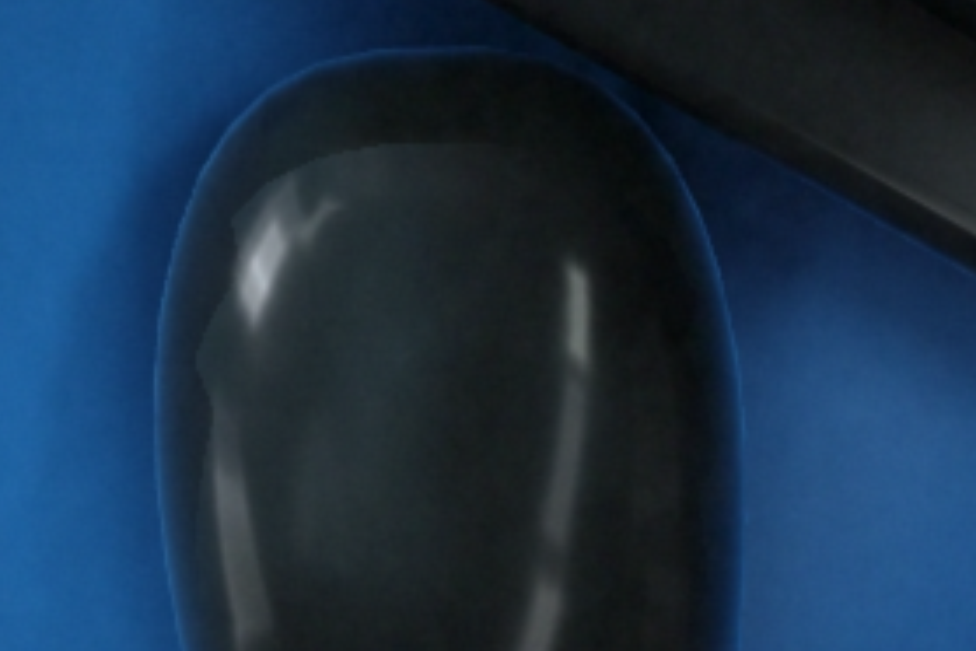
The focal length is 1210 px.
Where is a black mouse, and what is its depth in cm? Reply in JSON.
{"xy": [428, 299], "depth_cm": 9.2}
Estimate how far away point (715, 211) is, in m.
0.12
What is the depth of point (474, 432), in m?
0.09
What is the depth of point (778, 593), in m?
0.15
